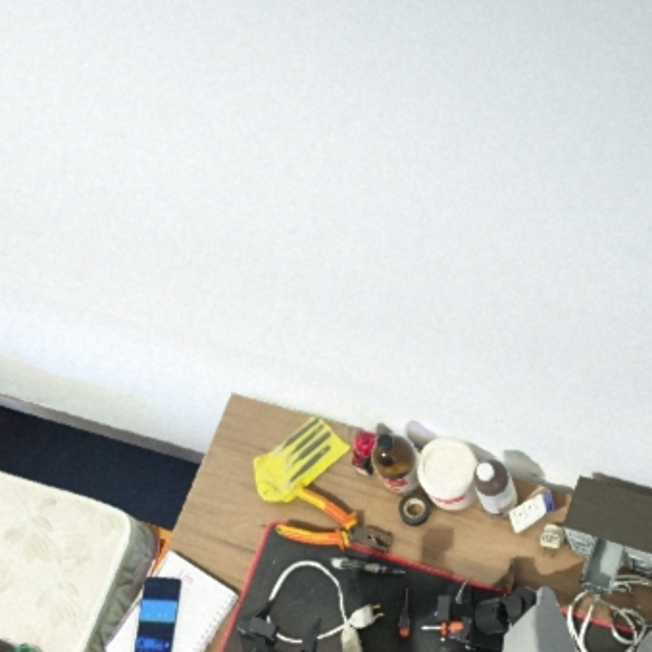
Input: Let me know the depth of the surface at (85,597).
A. 3.61m
B. 2.03m
C. 1.14m
D. 6.42m
Output: A. 3.61m
Input: Let me check the distance from the yellow tool pouch @ (291,472) to the phone @ (158,639).
A. 0.76m
B. 0.21m
C. 0.40m
Output: C. 0.40m
Input: How far is the phone @ (158,639) from me, looking through this camera?
A. 3.24m
B. 6.71m
Output: A. 3.24m
Input: In the actual world, the bottle @ (491,477) is how far from the parts cabinet @ (635,529)?
A. 0.10m
B. 0.26m
C. 0.42m
D. 0.17m
Output: B. 0.26m
Input: Along the viewing direction, how far away is the yellow tool pouch @ (291,472)?
A. 6.71m
B. 27.35m
C. 13.55m
D. 3.33m
Output: D. 3.33m
Input: Is the parts cabinet @ (635,529) in excess of 1.8m from the lens?
A. No
B. Yes
Output: B. Yes
Input: Distance of the bottle @ (491,477) from the lens?
A. 3.04m
B. 1.47m
Output: A. 3.04m
